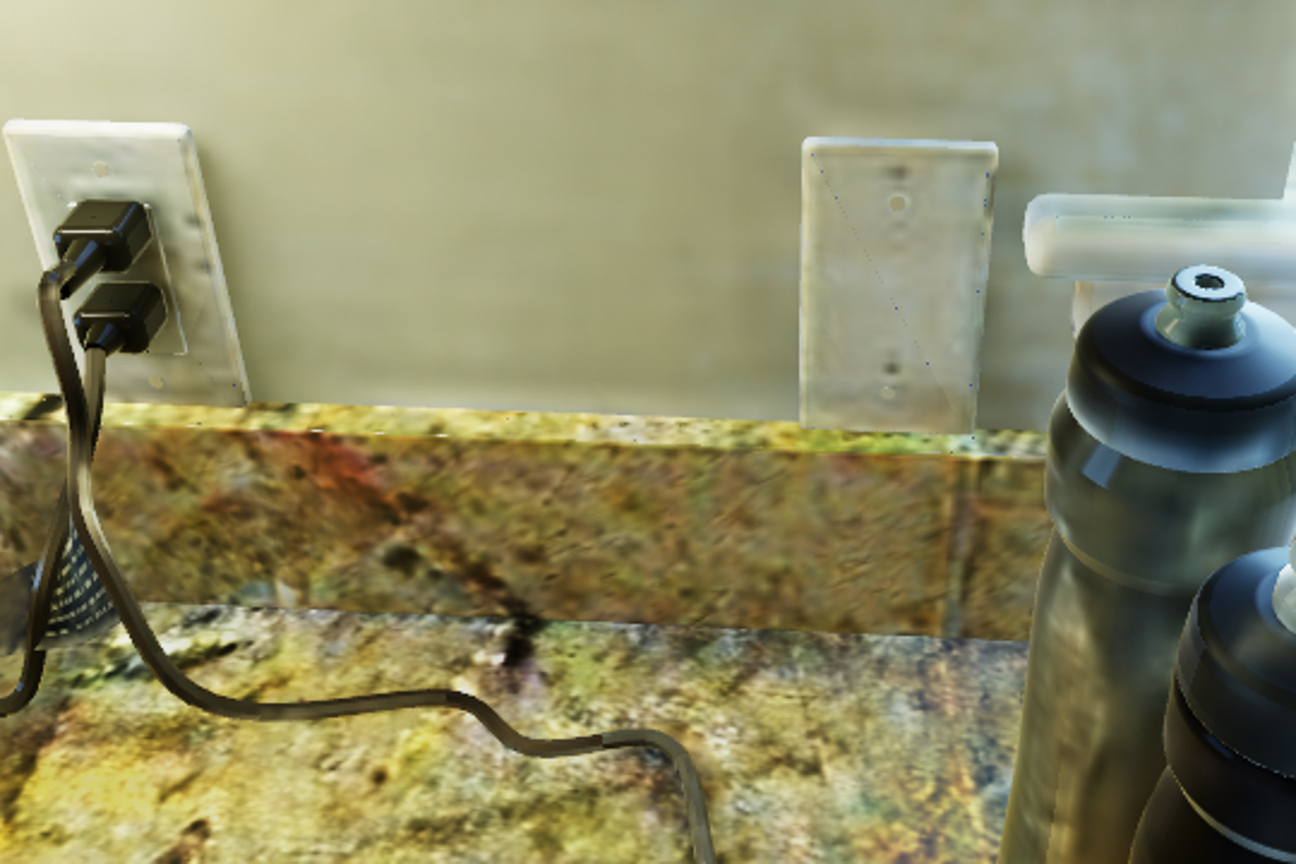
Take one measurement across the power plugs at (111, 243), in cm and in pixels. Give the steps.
True size ≈ 3.3 cm
Endpoints: (57, 251), (150, 239)
Apparent size = √((150 - 57)² + (251 - 239)²) = 94 px
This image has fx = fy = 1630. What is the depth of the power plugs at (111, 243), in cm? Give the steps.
Depth = focal length · true size / apparent size = 1630 · 3.3 / 94 = 57.2 cm
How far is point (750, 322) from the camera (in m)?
0.642
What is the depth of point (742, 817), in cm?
62.3
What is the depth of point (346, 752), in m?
0.651
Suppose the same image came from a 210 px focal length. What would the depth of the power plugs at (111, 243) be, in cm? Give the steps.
Depth = focal length · true size / apparent size = 210 · 3.3 / 94 = 7.4 cm
